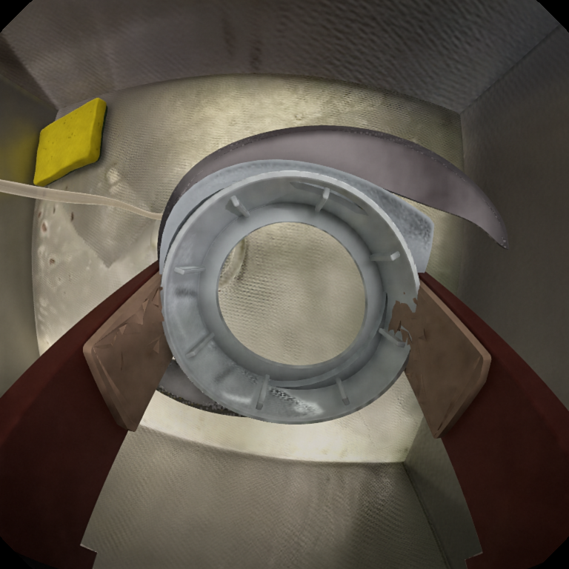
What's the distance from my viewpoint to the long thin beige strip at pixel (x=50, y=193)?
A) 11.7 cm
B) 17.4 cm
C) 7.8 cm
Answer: C) 7.8 cm
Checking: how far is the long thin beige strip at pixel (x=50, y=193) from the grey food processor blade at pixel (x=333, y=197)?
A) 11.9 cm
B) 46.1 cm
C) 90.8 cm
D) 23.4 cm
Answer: A) 11.9 cm
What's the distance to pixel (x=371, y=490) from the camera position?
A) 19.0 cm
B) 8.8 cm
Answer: A) 19.0 cm
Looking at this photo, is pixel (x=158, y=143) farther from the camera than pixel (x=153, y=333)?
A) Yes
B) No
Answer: A) Yes
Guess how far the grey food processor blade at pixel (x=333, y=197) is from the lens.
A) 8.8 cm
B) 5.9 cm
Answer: B) 5.9 cm
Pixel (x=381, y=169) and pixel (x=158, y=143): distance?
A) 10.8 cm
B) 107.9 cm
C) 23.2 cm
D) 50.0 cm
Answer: C) 23.2 cm
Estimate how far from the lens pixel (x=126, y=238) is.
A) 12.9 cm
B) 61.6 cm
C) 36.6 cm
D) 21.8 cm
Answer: D) 21.8 cm
